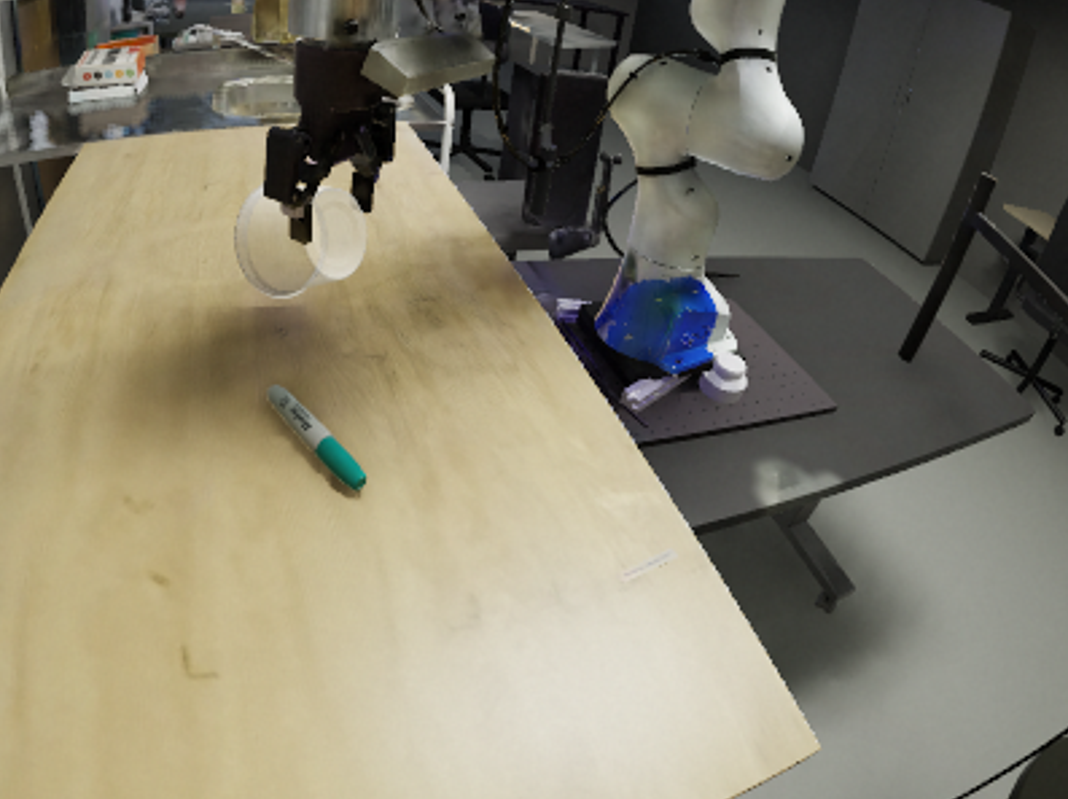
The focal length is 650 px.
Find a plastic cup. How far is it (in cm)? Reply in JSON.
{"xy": [316, 264], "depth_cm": 55.1}
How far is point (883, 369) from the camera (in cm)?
101.2
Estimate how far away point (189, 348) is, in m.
0.615
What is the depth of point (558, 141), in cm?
165.5
